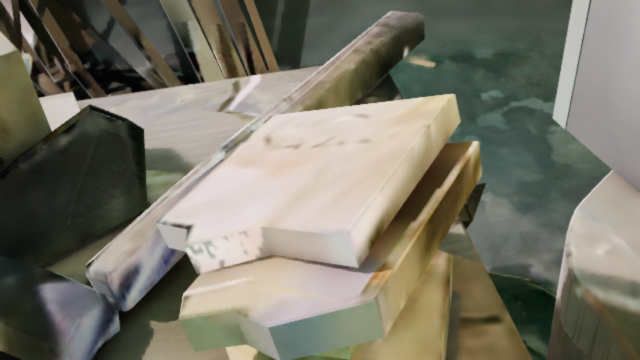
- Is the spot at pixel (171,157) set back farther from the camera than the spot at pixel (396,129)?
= yes
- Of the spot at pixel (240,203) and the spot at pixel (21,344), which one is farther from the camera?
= spot at pixel (21,344)
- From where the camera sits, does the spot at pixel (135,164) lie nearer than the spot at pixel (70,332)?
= no
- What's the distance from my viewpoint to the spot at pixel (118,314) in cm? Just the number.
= 23.5
